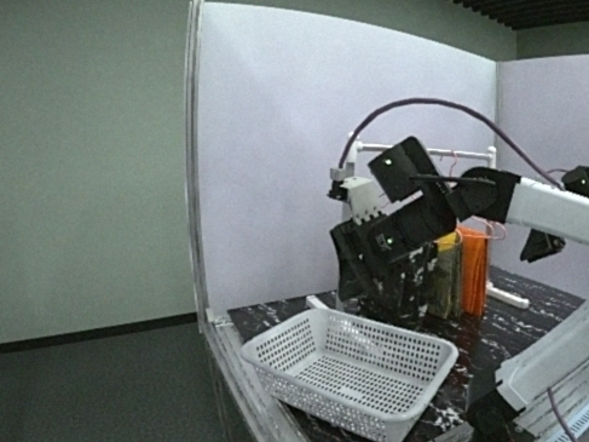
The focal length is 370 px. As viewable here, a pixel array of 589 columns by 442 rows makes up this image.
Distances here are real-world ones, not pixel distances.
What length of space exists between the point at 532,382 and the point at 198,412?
5.532ft

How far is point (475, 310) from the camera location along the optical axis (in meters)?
0.957

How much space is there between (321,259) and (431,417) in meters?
0.671

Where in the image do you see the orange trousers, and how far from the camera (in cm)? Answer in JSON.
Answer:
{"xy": [474, 268], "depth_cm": 91.4}

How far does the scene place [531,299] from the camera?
1042 millimetres

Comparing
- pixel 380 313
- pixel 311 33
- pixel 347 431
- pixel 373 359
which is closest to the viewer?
pixel 347 431

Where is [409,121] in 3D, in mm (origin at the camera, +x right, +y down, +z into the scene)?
(385, -350, 1220)

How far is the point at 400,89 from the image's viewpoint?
3.885 feet

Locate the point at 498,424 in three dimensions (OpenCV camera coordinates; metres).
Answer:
(0.262, 0.266, 0.384)

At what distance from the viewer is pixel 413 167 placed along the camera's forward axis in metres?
0.410

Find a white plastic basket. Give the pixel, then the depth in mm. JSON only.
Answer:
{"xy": [319, 325], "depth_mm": 822}

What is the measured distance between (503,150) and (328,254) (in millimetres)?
868

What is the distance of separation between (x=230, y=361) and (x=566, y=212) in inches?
28.81

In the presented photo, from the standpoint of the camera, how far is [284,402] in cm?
64.9

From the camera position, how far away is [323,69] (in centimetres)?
107.3

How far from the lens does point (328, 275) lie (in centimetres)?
120.3

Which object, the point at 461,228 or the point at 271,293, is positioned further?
the point at 271,293

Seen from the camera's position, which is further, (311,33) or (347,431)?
(311,33)

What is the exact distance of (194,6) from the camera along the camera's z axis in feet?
2.839
